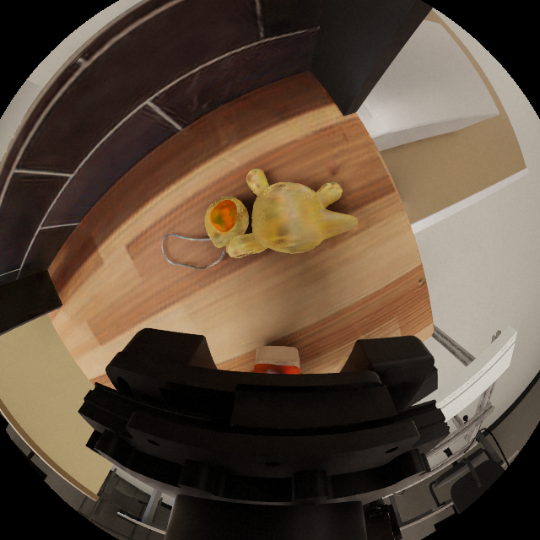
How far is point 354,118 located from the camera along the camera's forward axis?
11.5cm

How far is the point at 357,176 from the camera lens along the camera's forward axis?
12.5 cm

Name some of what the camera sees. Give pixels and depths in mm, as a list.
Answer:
- yellow plush toy (274, 212): 97 mm

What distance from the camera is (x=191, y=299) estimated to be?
0.15 meters

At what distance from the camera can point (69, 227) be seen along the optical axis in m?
0.13

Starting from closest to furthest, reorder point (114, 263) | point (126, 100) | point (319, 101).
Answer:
point (126, 100), point (319, 101), point (114, 263)

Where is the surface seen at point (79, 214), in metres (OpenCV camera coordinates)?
(-0.161, -0.047, 0.125)

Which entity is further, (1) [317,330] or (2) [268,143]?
(1) [317,330]

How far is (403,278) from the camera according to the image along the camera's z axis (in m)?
0.14

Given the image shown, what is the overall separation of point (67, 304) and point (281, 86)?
0.942 feet

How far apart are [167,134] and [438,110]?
24.1 centimetres

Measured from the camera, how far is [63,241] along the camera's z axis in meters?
0.14

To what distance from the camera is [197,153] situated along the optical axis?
0.408 ft

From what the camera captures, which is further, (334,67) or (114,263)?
(114,263)

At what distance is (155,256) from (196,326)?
6.1cm

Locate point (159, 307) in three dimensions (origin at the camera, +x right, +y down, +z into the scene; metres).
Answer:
(-0.087, 0.030, 0.151)

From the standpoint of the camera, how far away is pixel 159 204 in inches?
5.23

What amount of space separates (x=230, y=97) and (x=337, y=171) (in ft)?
0.29
